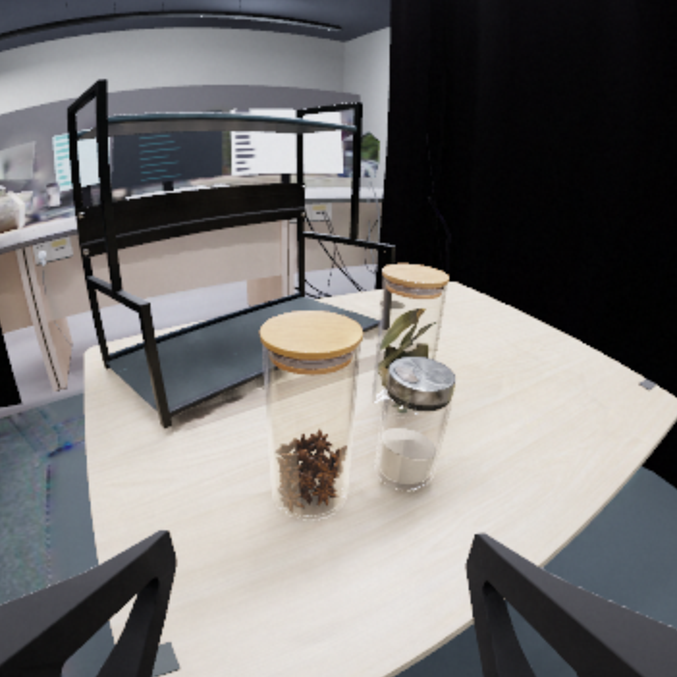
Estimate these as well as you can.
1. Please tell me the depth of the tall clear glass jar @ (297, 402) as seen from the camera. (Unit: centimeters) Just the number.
25.4
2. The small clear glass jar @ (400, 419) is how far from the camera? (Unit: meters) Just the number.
0.312
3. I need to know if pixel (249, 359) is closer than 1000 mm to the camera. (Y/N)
Y
